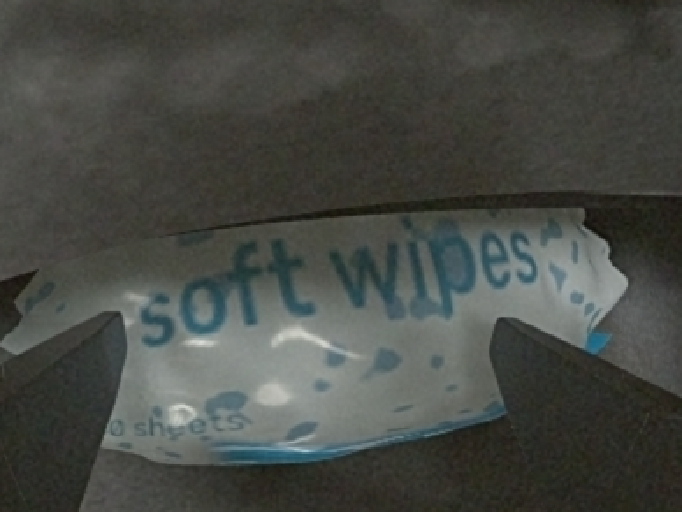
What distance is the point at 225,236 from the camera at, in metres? ~0.140 m
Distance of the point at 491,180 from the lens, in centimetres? ~7.9 cm
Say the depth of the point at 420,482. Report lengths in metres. ~0.150 m
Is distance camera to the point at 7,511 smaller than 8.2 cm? yes
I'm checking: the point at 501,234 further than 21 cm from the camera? no
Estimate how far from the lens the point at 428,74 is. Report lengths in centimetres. ~5.7 cm
